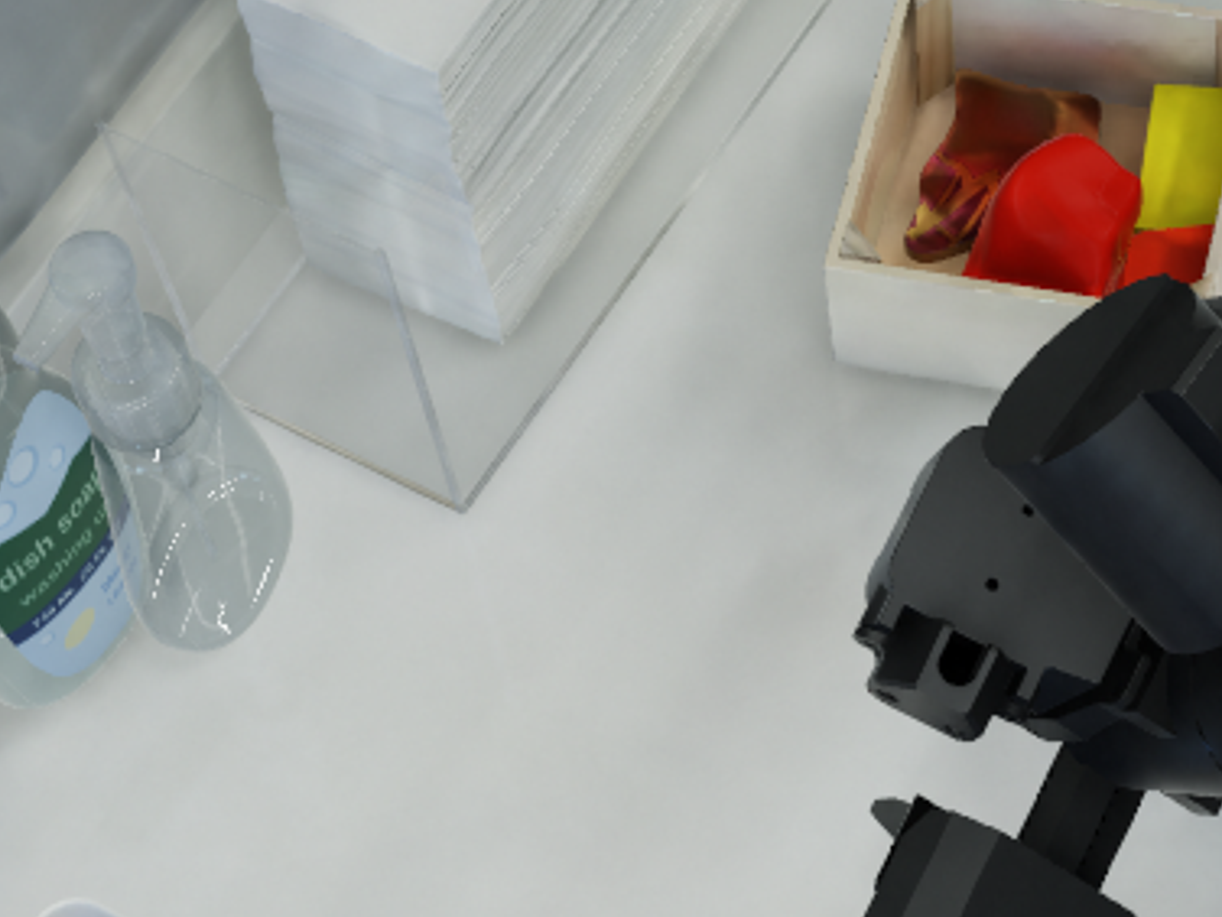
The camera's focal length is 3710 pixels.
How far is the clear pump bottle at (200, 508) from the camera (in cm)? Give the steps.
Real size ≈ 6.5 cm
Endpoints: (117, 564), (275, 458)
Size in pixels = √((275 − 117)² + (564 − 458)²) = 190 px
Depth = focal length × real size / size in pixels = 3710 × 6.5 / 190 = 126.9 cm
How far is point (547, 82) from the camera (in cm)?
126.6
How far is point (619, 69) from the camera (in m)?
1.319
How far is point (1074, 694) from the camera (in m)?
0.869
